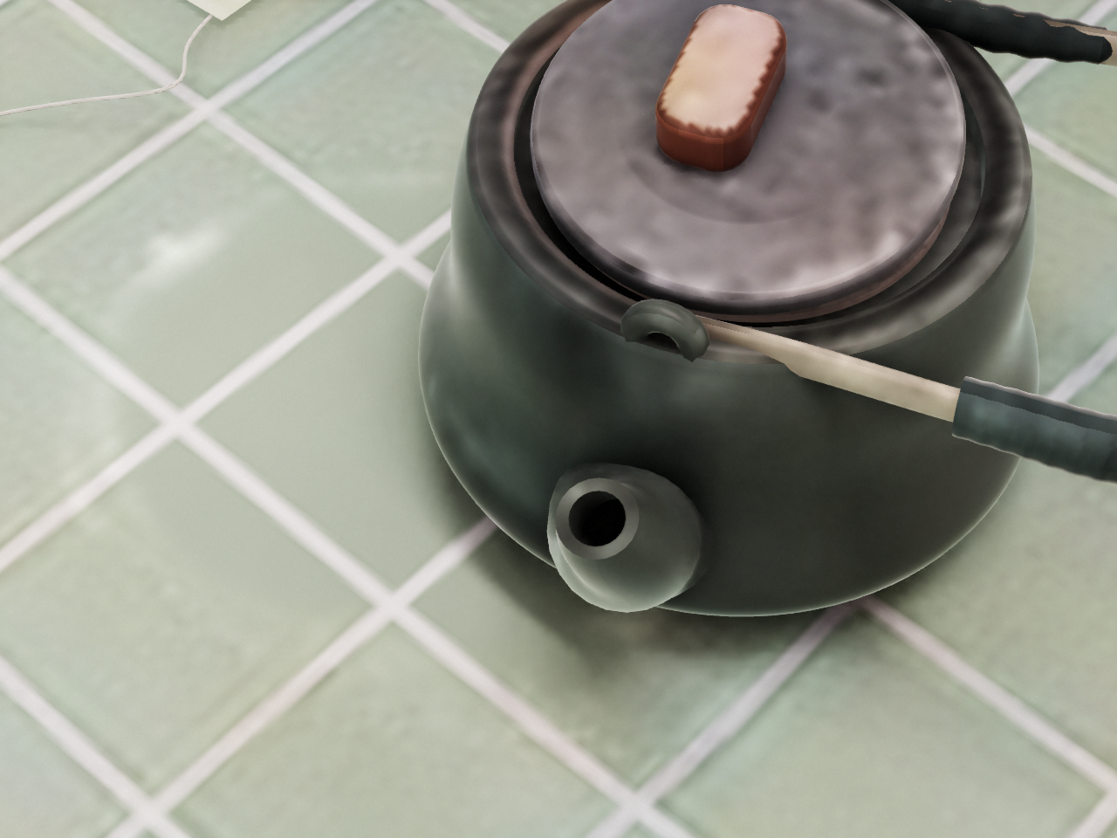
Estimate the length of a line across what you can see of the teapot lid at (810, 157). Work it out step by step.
Real size: about 5.9 cm
Endpoints: (531, 157), (964, 157)
Size in pixels = 964 - 531 = 433 px
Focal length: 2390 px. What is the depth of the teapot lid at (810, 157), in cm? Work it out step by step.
Distance from the camera = focal length * real size / size in pixels = 2390 * 5.9 / 433 = 32.6 cm
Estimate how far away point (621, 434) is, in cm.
32.4
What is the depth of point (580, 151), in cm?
32.7
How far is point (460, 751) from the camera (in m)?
0.347
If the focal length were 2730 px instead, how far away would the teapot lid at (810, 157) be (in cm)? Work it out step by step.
Distance from the camera = focal length * real size / size in pixels = 2730 * 5.9 / 433 = 37.2 cm
